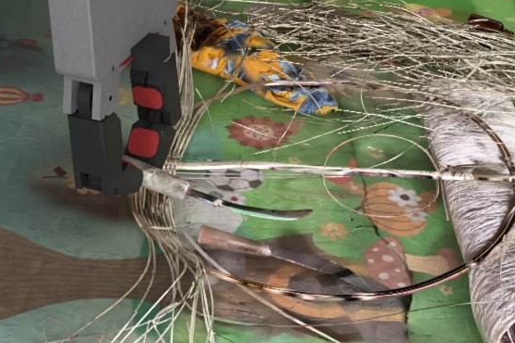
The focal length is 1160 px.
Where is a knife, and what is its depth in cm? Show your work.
Position in the image: (235, 241)
Opposite edges: (198, 234), (363, 280)
Size in the image = sqrt((363 - 198)^2 + (280 - 234)^2) = 171 px
True size ≈ 21.0 cm
Distance = focal length * true size / size in the image = 1160 * 21.0 / 171 = 142.5 cm
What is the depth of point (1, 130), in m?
1.617
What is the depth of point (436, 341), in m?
1.335
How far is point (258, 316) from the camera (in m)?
1.333
